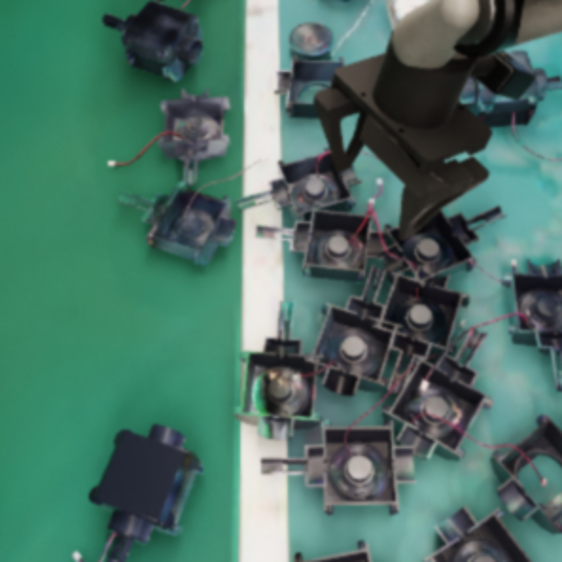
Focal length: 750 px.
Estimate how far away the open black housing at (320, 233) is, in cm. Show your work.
Actual span ≈ 7.0 cm
Edges: (319, 204), (322, 278)
Span in pixels = √((322 − 319)² + (278 − 204)²) = 74 px
Depth = focal length × actual span / span in pixels = 750 × 7.0 / 74 = 70.9 cm
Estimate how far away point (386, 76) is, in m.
0.485
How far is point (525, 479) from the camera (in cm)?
58.9
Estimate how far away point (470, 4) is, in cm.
40.0
